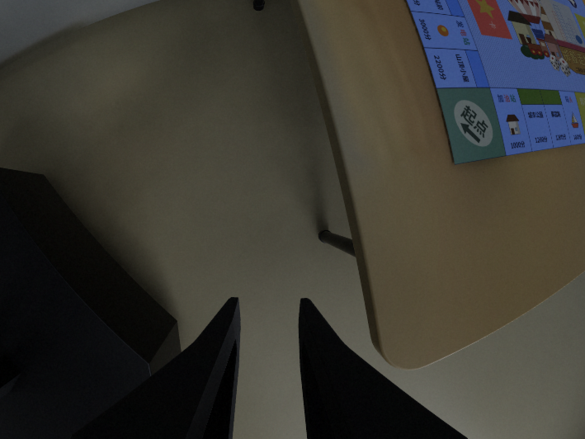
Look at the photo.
Query: i need the depth for point (224, 58)
Result: 26.4 inches from the camera.
Query: How much farther off is point (494, 369) than point (95, 158)?
Result: I'd say 6.6 inches.
Query: Tell me the distance between the camera and the blue game board seen at (488, 42).
Result: The blue game board seen at (488, 42) sits about 8.0 inches away.
Query: From where this photo was taken, how far away is point (126, 40)?
Result: Its depth is about 25.0 inches.
Query: Which is closer: point (325, 309), point (417, 186)?
Result: Point (417, 186) is closest.
Query: Please verify whether the lens is less than 63 inches from point (176, 25).
Result: Yes.
Query: how far is point (494, 369) from the blue game board seen at (488, 42) in real life
Result: 40.4 inches
